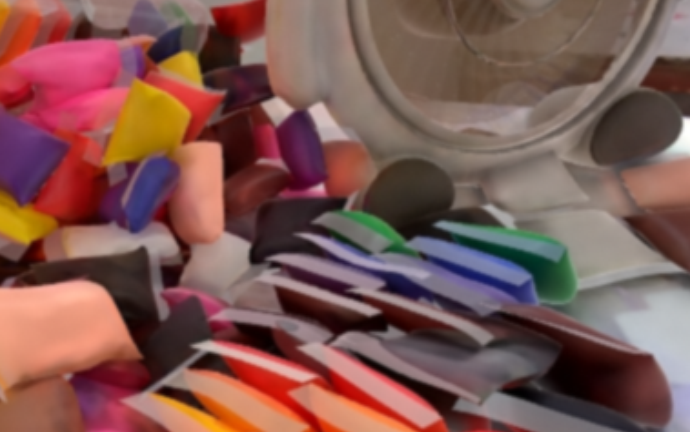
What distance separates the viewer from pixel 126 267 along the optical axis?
0.804 ft

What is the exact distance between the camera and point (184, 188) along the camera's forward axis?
0.301 m

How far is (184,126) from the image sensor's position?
0.331 m

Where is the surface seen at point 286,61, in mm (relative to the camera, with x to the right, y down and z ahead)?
(-35, -86, 318)

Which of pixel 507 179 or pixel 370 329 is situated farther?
pixel 507 179

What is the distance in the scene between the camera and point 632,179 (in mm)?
373

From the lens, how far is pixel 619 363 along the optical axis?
19.5 cm

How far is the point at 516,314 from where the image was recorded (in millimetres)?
210

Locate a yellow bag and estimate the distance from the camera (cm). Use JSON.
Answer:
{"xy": [130, 113], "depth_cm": 28.7}

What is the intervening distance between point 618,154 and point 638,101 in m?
0.033

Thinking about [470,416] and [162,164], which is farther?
[162,164]

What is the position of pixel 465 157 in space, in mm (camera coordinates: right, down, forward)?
(71, -34, 360)

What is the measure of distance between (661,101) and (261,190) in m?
0.256

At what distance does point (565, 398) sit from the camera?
7.29 inches

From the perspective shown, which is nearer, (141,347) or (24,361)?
(24,361)

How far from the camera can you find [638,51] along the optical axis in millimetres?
381

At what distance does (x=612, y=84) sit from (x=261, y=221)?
233 millimetres

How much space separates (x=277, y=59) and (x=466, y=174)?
14.2cm
